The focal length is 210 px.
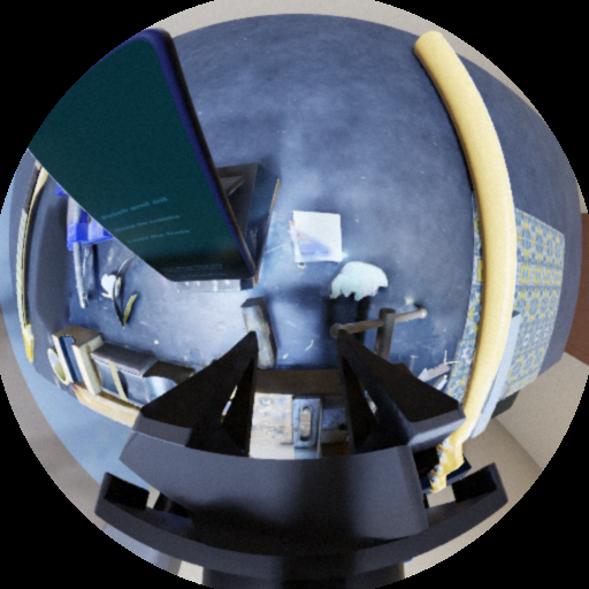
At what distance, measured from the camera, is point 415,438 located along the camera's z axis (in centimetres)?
3.6

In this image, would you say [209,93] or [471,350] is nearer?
[209,93]

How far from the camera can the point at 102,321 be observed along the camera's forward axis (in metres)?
0.22

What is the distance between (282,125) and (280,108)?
0.084ft

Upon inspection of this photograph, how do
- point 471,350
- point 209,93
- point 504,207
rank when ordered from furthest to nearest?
point 471,350, point 209,93, point 504,207

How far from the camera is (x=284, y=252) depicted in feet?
0.66

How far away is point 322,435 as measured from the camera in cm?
17.5

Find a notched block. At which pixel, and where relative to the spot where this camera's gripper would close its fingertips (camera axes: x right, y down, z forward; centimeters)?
[73, 360], offset (-36.4, 8.4, 7.8)

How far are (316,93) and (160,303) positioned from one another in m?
0.30

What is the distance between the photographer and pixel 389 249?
199 mm

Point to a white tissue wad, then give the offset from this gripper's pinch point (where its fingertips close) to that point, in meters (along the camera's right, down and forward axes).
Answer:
(354, 275), offset (0.056, -0.043, 0.078)

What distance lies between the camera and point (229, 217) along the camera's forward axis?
86 millimetres

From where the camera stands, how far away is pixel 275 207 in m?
0.19

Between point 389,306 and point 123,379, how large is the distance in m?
0.36

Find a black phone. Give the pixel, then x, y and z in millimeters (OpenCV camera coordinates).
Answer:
(152, 150), at (-45, -46, 45)

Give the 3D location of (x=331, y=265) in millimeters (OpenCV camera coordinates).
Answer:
(37, -29, 204)

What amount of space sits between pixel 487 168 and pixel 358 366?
0.858ft

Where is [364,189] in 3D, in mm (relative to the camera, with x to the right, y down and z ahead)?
(70, -106, 186)

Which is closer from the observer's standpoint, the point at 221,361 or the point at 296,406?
the point at 221,361

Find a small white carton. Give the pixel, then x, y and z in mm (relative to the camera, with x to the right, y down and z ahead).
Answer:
[328, 245], at (30, -44, 183)

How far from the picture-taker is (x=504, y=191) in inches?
4.99
